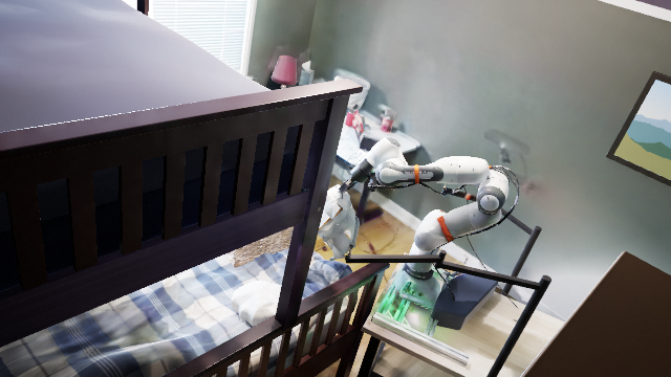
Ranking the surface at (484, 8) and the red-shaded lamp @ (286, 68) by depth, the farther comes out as the red-shaded lamp @ (286, 68).
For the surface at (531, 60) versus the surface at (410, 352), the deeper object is the surface at (531, 60).
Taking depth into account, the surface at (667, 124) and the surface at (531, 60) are 0.9 m apart.
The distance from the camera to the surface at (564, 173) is 3.2 m.
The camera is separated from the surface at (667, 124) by 2.7 m.
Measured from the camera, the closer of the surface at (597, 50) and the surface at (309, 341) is the surface at (309, 341).
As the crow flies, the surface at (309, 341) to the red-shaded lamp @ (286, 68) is 2.3 m.
